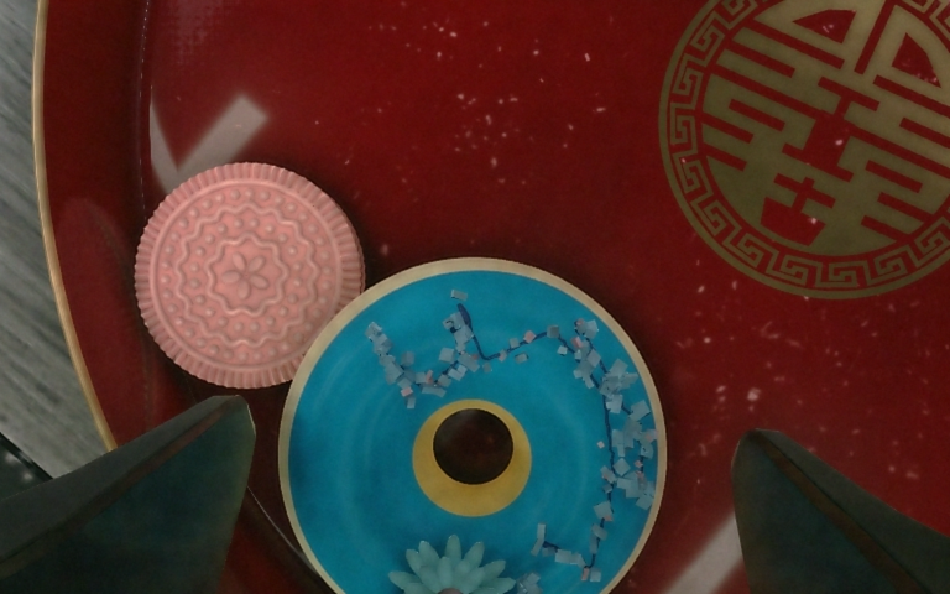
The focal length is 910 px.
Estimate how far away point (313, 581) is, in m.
0.183
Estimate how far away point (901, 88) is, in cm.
18.2
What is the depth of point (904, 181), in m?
0.182
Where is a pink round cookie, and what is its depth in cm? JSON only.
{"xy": [252, 241], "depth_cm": 17.4}
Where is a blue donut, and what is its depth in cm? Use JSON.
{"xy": [562, 482], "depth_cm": 15.0}
